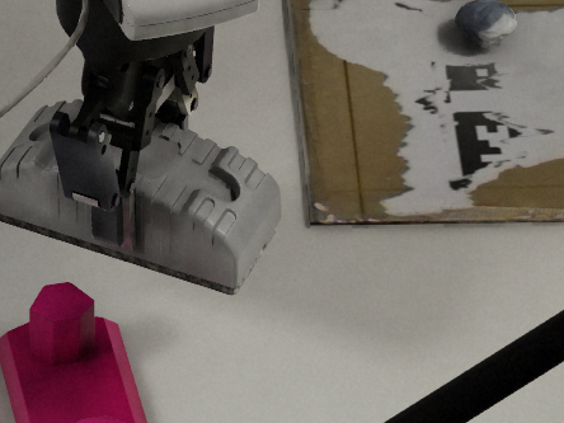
From the camera's viewpoint, the farther of point (x=382, y=20) and the magenta holder @ (x=64, y=416) is point (x=382, y=20).
The camera is separated from point (x=523, y=107) by 6 ft.
From the viewpoint of this photo, point (x=402, y=164) is 6 ft away.
